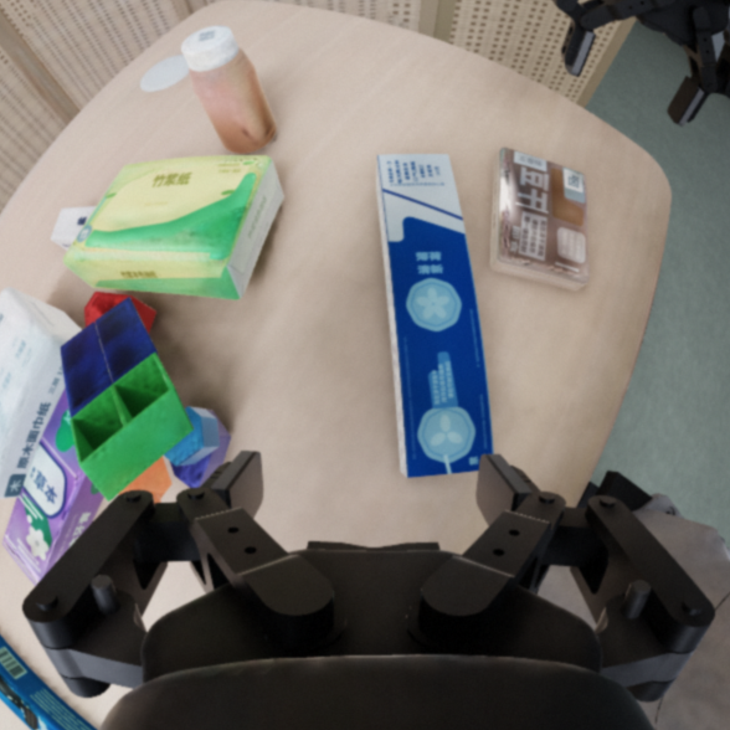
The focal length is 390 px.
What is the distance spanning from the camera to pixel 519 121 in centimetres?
32.2

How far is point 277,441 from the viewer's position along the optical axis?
26.6 centimetres

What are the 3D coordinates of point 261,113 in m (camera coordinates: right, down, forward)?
(-0.086, -0.213, 0.273)

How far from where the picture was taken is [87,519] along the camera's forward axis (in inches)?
9.54

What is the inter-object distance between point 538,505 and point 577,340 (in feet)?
0.75

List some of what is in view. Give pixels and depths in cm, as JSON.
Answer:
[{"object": "brown drink bottle", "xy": [240, 99], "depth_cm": 24.4}, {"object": "brown package", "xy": [555, 202], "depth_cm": 27.6}, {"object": "white tissue pack", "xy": [6, 427], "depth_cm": 18.9}, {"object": "blue small box", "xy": [32, 673], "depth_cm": 21.1}]

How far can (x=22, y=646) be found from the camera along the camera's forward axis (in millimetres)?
220

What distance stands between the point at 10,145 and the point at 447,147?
3.824ft

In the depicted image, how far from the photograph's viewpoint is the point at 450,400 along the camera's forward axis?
228mm

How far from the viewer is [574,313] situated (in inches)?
11.15

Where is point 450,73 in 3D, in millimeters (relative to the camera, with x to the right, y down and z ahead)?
(94, -317, 334)

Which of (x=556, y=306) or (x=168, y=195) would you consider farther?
(x=556, y=306)

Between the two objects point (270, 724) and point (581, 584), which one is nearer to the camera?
point (270, 724)

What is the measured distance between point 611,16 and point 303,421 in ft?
1.14

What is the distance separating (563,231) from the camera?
0.889 feet

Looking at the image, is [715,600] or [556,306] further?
[556,306]

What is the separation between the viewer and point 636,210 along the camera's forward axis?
0.30 metres

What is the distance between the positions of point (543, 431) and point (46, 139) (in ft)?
4.38
